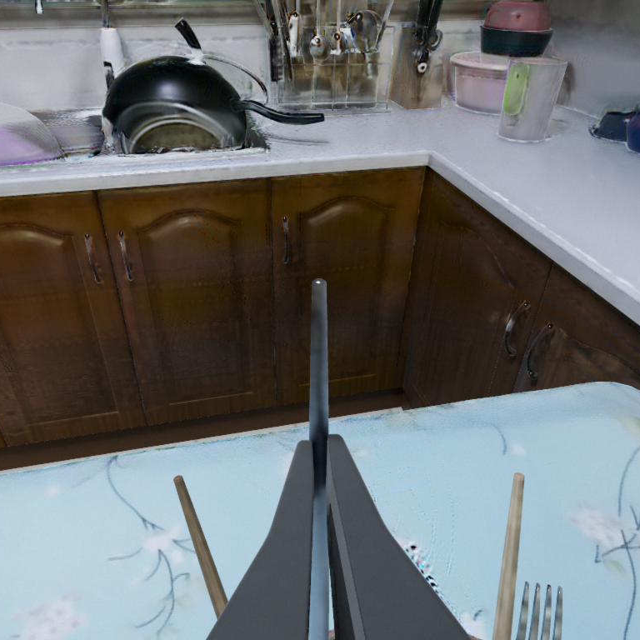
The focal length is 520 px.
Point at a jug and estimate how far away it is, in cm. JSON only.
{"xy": [536, 104], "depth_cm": 117.4}
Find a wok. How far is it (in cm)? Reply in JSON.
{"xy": [161, 108], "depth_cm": 109.1}
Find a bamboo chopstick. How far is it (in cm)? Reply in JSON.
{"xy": [509, 572], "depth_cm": 20.7}
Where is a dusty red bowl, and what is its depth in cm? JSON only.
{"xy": [504, 9], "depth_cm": 137.3}
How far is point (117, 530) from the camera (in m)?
0.45
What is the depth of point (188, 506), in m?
0.21
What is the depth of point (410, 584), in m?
0.08
